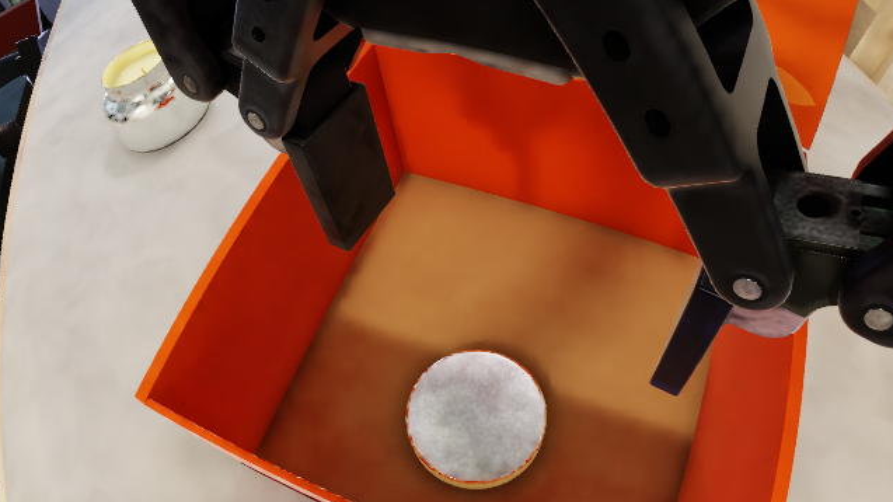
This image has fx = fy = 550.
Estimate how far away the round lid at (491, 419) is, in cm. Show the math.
Real span ≈ 6.3 cm
Edges: (405, 419), (546, 419)
Apparent span = 546 - 405 = 141 px
Depth = focal length × real span / apparent span = 550 × 6.3 / 141 = 24.6 cm
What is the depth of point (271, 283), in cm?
22.4
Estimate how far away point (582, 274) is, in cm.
28.2
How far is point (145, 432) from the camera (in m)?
0.26
